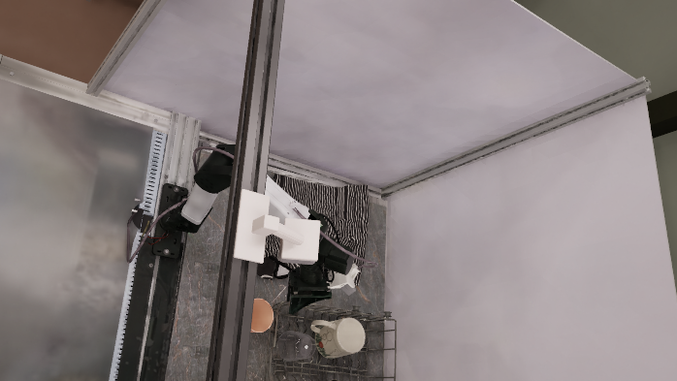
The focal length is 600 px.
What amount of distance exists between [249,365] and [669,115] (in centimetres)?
126.2

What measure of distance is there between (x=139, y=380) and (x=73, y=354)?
0.17 metres

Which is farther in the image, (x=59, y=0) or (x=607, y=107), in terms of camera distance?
(x=59, y=0)

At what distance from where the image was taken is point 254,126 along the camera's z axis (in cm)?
67.0

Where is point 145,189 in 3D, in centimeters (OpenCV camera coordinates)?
(-51.4, -0.2, 160.7)

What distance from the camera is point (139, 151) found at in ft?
5.32

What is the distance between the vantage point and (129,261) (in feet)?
4.75

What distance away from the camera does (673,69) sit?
62.07 inches

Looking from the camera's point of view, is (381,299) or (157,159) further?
(381,299)

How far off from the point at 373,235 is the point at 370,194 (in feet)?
0.54

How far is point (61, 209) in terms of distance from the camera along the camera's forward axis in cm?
146.4

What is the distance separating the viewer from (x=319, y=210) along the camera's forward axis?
1920 millimetres

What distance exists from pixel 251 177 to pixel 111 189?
3.328 ft

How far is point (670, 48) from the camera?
1.60 metres

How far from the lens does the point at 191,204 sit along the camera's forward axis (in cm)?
143.6

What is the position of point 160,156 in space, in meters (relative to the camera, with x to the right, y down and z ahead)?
(-0.490, -0.093, 1.658)

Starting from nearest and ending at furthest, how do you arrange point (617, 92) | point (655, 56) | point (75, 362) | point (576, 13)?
point (75, 362)
point (617, 92)
point (655, 56)
point (576, 13)
